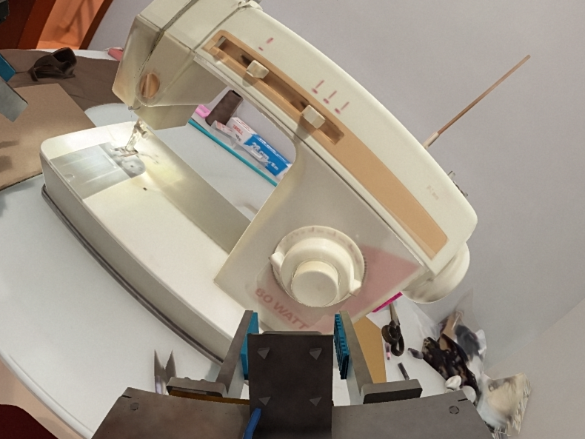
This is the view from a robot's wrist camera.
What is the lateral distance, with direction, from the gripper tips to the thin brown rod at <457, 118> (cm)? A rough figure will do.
15 cm to the right
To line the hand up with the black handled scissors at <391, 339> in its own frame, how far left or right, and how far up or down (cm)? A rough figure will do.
20 cm to the right, 24 cm down
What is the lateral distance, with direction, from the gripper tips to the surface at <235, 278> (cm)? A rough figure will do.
6 cm to the left
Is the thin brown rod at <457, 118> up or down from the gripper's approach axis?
up
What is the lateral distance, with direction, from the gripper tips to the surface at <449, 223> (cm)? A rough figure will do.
12 cm to the right
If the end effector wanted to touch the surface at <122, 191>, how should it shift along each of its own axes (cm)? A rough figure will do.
18 cm to the left, 9 cm up, 8 cm forward
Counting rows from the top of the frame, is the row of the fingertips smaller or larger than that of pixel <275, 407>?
smaller
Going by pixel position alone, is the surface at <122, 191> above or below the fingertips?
above
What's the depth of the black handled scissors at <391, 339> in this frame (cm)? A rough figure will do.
56 cm
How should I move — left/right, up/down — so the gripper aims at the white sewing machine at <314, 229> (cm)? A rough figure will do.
1 cm to the right, 6 cm up
